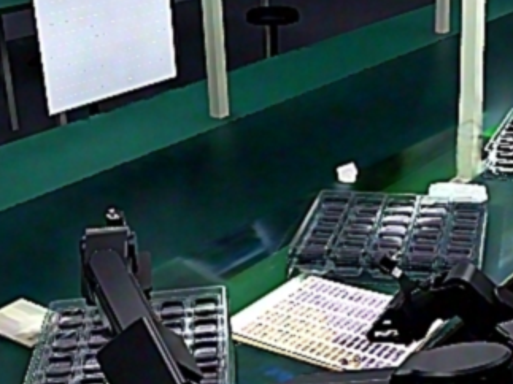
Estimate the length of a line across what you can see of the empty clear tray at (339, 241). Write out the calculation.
Real span ≈ 37.6 cm
Edges: (302, 224), (484, 234)
Span in pixels = √((484 − 302)² + (234 − 224)²) = 182 px
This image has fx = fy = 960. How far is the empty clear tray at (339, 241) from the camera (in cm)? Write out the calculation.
Distance from the camera = focal length × real span / span in pixels = 960 × 37.6 / 182 = 198.3 cm
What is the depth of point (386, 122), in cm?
279.4
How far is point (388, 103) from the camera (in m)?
2.965
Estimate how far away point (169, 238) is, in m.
2.071
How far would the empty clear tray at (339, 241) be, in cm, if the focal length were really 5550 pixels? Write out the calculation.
Distance from the camera = focal length × real span / span in pixels = 5550 × 37.6 / 182 = 1146.6 cm
